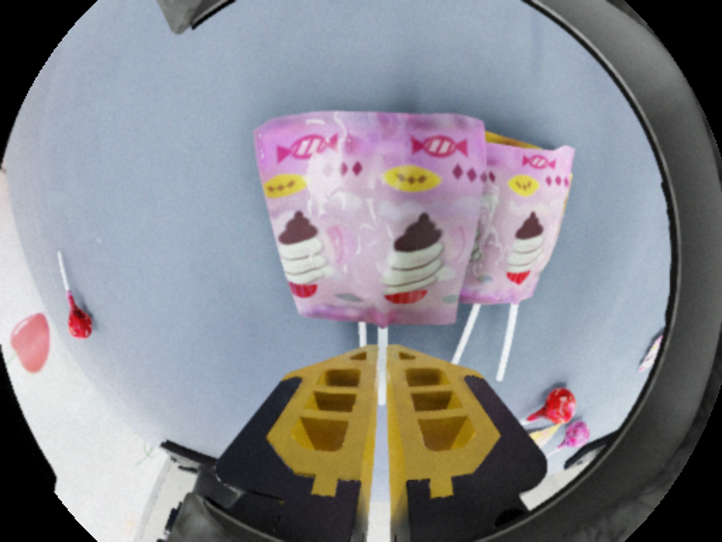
What is the distance between the camera and the pink round lollipop located at (578, 429)? Measure in cm. Use a full sentence.
The camera's distance to the pink round lollipop located at (578, 429) comes out to 15.8 cm.
What is the distance between the camera and the yellow wrapped flat lollipop located at (474, 312)? Measure in cm. Use a full sentence.
The camera's distance to the yellow wrapped flat lollipop located at (474, 312) comes out to 10.4 cm.
I need to point straight at the pink round lollipop located at (578, 429). How much left/right, how much up/down? Measure in cm. Use a full sentence.
Lining up the fingers on the pink round lollipop located at (578, 429) means moving them 20.7 cm to the right and 14.0 cm down.
to point at the yellow wrapped flat lollipop located at (474, 312) how must the gripper move in left right and up down
Measure in cm. Use a full sentence.
In its own frame, the gripper should go toward the yellow wrapped flat lollipop located at (474, 312) by 4.0 cm to the right and 0.8 cm up.
